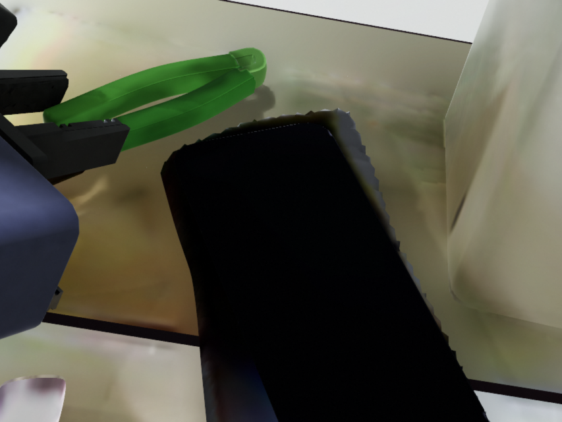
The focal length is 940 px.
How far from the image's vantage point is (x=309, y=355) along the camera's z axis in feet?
1.047

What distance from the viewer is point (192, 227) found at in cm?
35.0

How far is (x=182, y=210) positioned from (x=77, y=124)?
5.1cm

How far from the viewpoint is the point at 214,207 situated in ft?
1.163

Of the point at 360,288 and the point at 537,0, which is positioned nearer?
the point at 537,0

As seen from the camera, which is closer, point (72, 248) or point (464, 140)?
point (72, 248)

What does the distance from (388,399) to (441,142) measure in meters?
0.135

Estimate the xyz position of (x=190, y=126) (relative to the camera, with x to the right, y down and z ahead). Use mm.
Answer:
(-36, -34, 378)

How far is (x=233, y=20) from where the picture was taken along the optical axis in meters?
0.438

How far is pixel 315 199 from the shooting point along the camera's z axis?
1.193 feet

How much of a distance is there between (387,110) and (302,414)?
15.9 cm

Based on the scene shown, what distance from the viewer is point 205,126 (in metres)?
0.392

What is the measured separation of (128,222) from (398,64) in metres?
0.154

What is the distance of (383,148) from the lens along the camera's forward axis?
1.306ft

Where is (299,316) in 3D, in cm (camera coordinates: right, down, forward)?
(0.6, 3.7, 32.8)

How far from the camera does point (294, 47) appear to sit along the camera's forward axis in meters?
0.431

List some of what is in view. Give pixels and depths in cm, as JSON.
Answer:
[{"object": "green snips", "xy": [246, 65], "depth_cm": 40.1}]
